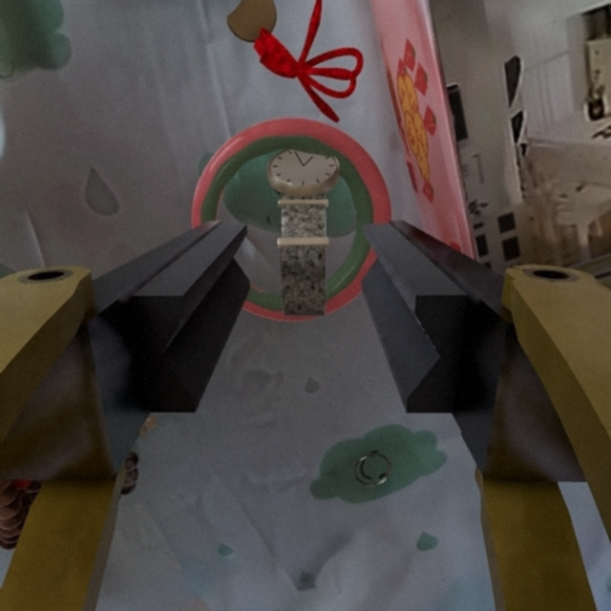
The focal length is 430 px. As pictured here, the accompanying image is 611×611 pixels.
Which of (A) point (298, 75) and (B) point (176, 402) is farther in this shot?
(A) point (298, 75)

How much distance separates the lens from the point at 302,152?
0.17 metres

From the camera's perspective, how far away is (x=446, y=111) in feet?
0.47

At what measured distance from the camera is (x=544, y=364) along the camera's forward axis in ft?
0.12

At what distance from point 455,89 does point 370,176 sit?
0.05 m

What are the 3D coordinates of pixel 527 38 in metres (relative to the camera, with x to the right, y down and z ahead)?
(0.093, -0.112, 0.182)

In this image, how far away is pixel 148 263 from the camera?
7.9cm

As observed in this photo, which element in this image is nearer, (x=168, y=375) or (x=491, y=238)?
(x=168, y=375)

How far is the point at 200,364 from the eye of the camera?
7.7cm

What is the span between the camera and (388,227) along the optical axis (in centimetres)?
11.9

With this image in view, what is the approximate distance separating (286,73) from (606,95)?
14.3 cm

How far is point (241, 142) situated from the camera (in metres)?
0.17

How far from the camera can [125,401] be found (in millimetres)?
61

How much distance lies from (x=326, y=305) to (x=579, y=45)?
0.508 feet

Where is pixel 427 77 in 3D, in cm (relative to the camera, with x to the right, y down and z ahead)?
(4.2, -7.9, 15.0)

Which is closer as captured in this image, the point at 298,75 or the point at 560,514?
the point at 560,514

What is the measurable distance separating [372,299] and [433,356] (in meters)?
0.04
